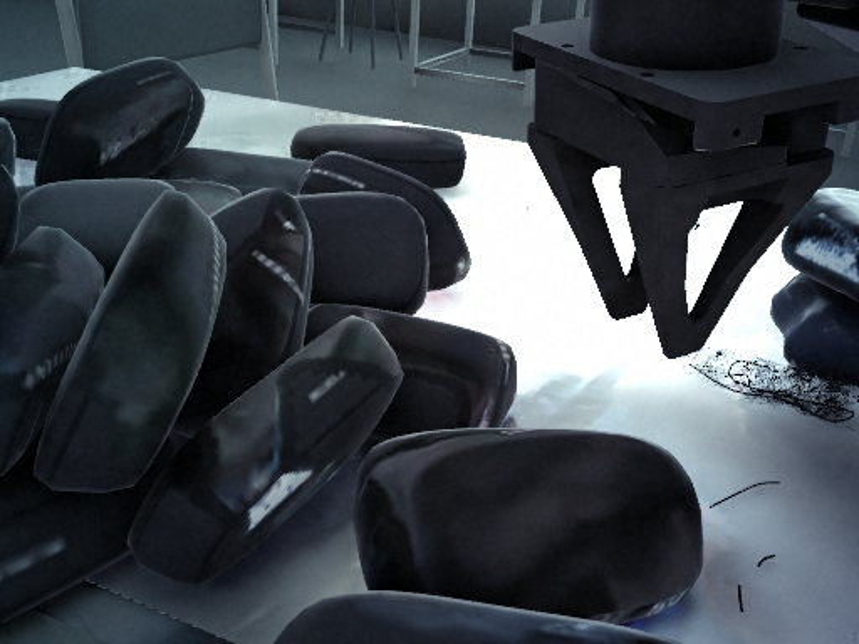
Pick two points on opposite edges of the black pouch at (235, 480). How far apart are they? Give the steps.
True size ≈ 12.7 cm
Opposite edges: (140, 564), (390, 345)
Size in the image = √((390 - 140)² + (564 - 345)²) = 332 px
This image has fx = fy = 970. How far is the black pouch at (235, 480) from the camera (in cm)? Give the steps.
Distance from the camera = focal length × true size / size in the image = 970 × 12.7 / 332 = 37.1 cm
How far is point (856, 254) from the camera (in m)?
0.498
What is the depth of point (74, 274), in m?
0.370
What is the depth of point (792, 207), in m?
0.302
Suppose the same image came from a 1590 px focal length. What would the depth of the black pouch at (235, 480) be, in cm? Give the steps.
Distance from the camera = focal length × true size / size in the image = 1590 × 12.7 / 332 = 60.8 cm
